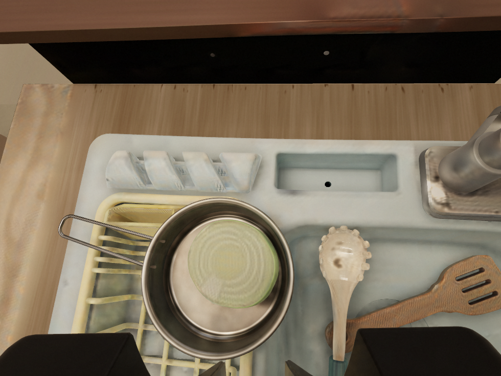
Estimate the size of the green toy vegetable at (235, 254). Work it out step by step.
Actual span ≈ 5.2 cm
Opposite edges: (219, 305), (246, 223)
Span in the image = sqrt((246 - 219)^2 + (305 - 223)^2) = 86 px
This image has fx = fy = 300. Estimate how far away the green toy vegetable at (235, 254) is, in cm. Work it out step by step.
Depth = focal length * actual span / span in the image = 300 * 5.2 / 86 = 18.1 cm
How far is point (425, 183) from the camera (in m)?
0.222
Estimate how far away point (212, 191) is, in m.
0.242
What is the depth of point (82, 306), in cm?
22.3
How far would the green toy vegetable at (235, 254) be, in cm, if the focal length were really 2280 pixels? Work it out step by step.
Depth = focal length * actual span / span in the image = 2280 * 5.2 / 86 = 137.9 cm
